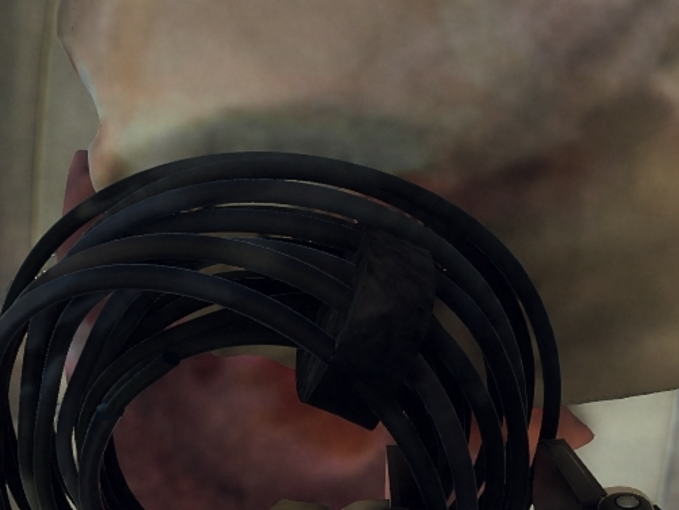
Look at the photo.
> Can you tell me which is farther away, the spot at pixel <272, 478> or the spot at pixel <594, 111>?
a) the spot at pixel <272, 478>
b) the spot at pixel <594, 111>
a
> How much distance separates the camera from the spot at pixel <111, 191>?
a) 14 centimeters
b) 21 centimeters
a
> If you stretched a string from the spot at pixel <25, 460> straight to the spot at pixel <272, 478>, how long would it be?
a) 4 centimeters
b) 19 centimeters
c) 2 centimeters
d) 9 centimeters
d
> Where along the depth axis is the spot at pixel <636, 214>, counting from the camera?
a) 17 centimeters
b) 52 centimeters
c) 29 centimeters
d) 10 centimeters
a
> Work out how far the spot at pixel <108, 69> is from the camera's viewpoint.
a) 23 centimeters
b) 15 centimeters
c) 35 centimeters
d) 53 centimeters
b
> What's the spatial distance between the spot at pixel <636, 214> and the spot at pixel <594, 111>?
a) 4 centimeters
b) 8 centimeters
a
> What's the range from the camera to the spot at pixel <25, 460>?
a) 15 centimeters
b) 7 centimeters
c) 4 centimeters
a
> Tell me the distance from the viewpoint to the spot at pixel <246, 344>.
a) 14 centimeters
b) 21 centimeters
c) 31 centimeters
a
